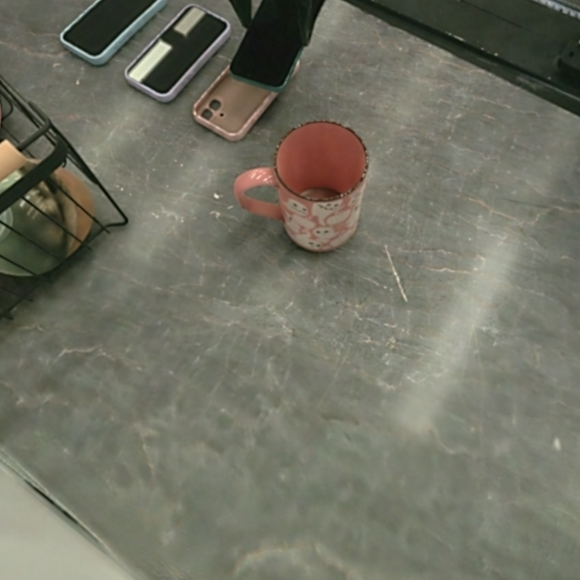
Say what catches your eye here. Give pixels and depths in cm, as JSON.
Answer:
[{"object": "pink patterned mug", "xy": [320, 160], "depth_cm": 45.6}, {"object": "pink phone case", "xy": [252, 103], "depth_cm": 55.2}, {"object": "purple phone case", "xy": [216, 44], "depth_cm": 58.0}, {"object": "black phone", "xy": [265, 47], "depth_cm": 49.8}, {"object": "light blue phone case", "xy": [96, 59], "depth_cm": 58.3}]

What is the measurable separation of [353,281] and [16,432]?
385 mm

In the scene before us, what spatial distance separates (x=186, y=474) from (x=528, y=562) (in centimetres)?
33.0

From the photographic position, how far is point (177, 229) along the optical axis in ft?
1.67

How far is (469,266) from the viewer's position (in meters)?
0.47

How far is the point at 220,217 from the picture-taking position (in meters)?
0.51

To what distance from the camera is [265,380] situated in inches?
17.59

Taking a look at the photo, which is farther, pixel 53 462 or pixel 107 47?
pixel 107 47

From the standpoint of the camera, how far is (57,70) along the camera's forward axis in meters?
0.59

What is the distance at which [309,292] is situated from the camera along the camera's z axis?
1.551 feet

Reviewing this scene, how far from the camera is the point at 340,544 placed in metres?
0.40

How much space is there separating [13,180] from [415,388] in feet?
1.46

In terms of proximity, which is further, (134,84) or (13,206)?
(134,84)

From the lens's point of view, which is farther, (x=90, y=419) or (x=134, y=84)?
(x=134, y=84)

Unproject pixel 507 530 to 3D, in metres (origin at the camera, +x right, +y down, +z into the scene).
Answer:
(0.204, 0.224, 0.388)

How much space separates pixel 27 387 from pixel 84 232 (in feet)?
0.57

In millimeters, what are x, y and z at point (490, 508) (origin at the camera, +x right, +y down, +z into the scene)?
(191, 207, 395)

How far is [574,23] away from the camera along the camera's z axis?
22.09 inches
